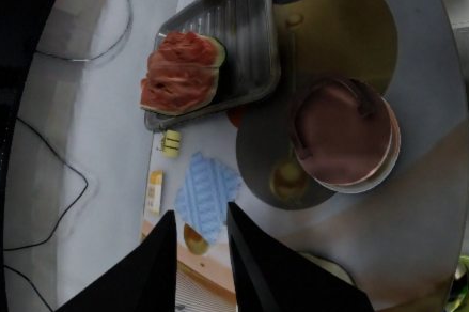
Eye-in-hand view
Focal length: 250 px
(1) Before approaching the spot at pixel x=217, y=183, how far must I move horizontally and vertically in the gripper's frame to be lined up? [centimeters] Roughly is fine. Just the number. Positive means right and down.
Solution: 3, 17
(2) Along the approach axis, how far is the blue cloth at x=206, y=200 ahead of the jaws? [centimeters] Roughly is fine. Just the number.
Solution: 25
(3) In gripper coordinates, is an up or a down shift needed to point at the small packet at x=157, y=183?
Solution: down
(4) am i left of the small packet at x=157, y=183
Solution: No.
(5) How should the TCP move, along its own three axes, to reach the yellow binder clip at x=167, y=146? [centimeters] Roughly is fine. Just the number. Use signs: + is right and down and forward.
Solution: -6, 15, 36
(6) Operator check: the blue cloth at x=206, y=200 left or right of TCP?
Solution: right
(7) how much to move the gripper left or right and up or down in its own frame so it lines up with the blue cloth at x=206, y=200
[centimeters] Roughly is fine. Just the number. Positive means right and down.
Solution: 2, 20
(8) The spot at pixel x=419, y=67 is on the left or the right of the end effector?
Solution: right
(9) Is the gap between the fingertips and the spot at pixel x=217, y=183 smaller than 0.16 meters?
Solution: No.
